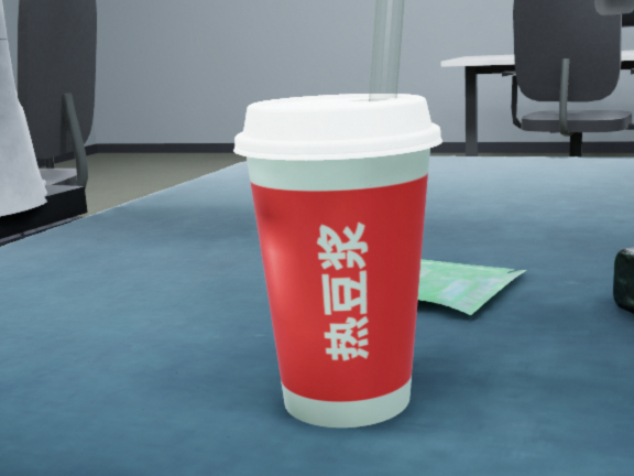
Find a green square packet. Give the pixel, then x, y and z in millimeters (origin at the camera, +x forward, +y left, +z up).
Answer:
[468,280], at (463, -88, -25)

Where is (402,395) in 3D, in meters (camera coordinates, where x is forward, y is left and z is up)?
(0.318, -0.034, -0.062)

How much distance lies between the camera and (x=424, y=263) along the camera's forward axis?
19.74 inches

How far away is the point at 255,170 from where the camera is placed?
296mm

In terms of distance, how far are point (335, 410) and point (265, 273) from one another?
59mm

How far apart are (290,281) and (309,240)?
0.020 m

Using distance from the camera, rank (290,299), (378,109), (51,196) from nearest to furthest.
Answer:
(378,109) → (290,299) → (51,196)

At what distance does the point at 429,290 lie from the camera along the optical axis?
1.469 ft

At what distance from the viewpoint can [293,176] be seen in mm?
282

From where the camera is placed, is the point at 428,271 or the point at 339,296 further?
the point at 428,271

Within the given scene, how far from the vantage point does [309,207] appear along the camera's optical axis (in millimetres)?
284

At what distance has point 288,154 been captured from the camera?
0.276m

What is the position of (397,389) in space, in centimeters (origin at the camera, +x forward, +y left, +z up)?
(31.5, -3.2, -5.9)

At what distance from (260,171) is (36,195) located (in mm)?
461

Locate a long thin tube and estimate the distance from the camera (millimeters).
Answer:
[384,84], 315 millimeters

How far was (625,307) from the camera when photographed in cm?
41.5

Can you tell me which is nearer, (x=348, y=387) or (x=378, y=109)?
(x=378, y=109)

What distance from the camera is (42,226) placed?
712mm

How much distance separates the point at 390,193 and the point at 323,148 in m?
0.031
